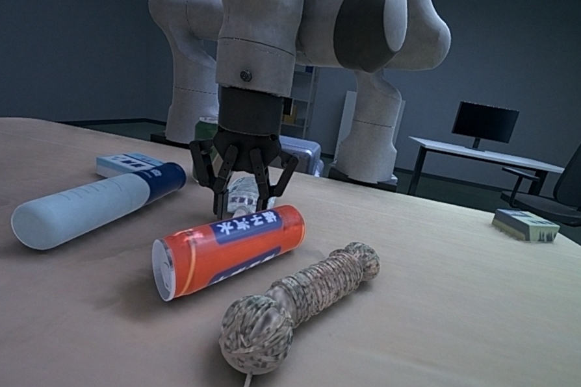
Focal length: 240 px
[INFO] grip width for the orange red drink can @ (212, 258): 5.0 cm.
